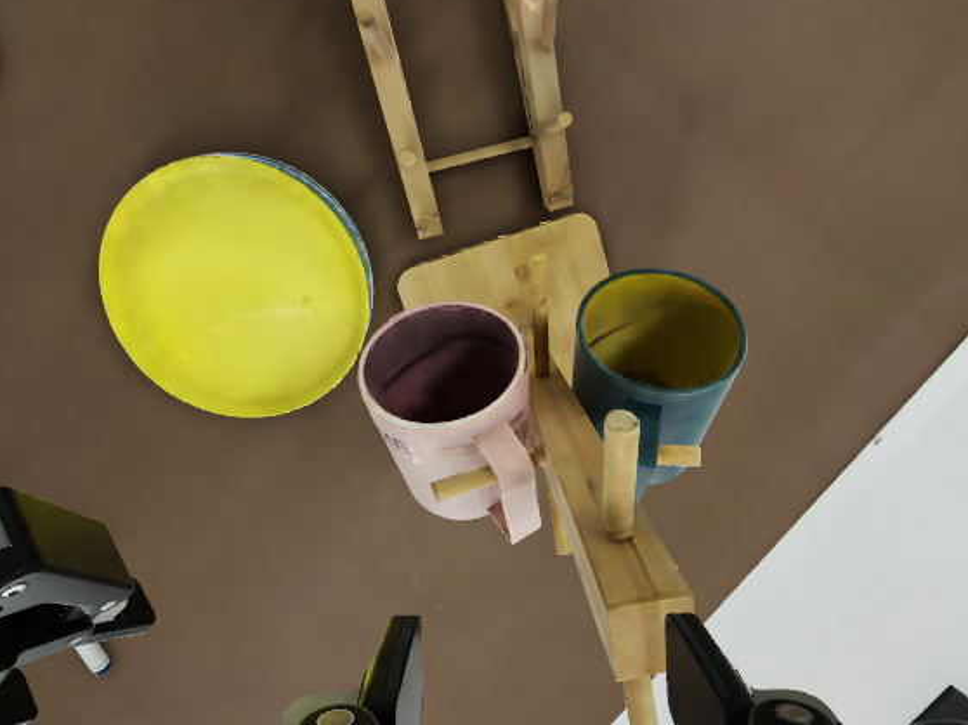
1. How long is a straight line from the fingertips to the pink mug at pixel <465, 352> in cm?
22.8 cm
2. how far from the wooden plate rack at pixel <542, 99> are the gripper tips right now
Use cm.
36.2 cm
3. Exercise: find the lateral displacement from the fingertips to the yellow plate at pixel <214, 240>. Use cm.
20.9 cm left
